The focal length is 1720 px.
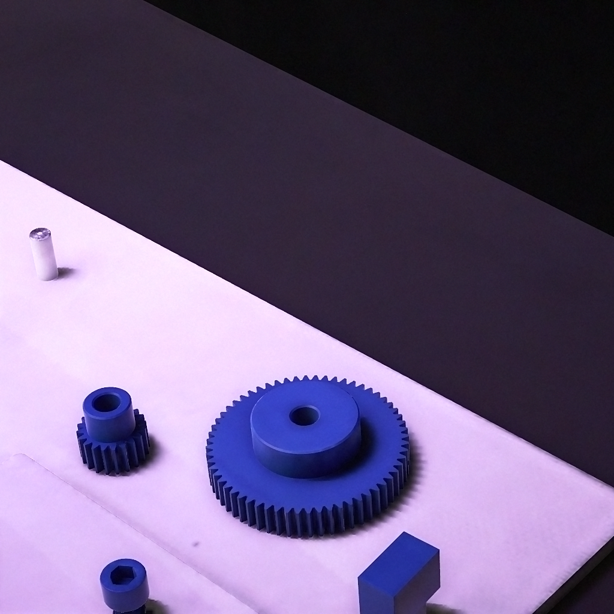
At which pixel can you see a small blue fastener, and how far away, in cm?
[123, 595], 46.0 cm

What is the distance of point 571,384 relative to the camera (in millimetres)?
568

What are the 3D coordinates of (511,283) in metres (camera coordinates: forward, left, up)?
(0.613, -0.073, 0.008)

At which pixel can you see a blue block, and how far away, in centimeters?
[402,563], 46.3 centimeters

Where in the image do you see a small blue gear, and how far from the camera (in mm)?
(124, 430), 532 mm

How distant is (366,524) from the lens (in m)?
0.513

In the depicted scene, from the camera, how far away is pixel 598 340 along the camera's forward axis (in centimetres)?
58.5

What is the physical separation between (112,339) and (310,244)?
90 millimetres

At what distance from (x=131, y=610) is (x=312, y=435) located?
0.082 m

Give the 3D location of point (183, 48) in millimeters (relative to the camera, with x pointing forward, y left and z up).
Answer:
(761, 54, 114)

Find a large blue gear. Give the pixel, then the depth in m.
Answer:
[334,444], 0.511 m

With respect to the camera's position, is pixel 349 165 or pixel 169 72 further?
pixel 169 72

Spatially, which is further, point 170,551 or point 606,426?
point 606,426

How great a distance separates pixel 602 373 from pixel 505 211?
0.099 metres

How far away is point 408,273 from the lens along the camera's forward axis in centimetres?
62.2

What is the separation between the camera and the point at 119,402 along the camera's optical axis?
536 mm

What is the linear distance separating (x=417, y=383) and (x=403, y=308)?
50 mm

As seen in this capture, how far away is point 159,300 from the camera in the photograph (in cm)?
60.5

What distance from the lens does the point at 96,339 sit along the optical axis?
1.937 feet

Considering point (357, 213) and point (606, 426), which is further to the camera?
point (357, 213)

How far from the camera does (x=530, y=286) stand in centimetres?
61.1
